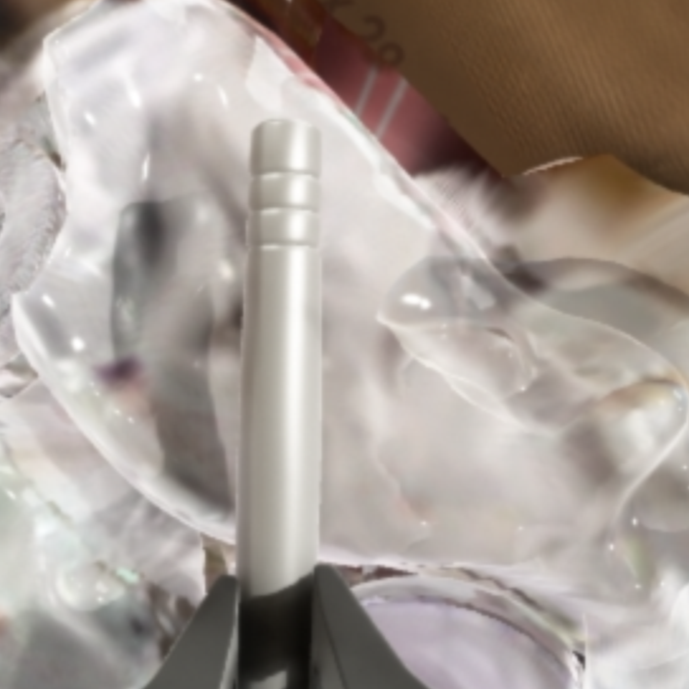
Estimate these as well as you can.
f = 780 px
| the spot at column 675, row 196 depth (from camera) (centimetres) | 12.5 |
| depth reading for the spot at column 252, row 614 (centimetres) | 10.4 |
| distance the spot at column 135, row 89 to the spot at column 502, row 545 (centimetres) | 9.9 |
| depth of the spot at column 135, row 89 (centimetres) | 13.1 |
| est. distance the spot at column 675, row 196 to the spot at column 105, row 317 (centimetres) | 10.2 |
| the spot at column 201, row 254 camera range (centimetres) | 13.6 |
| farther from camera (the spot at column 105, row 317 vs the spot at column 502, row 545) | spot at column 105, row 317 |
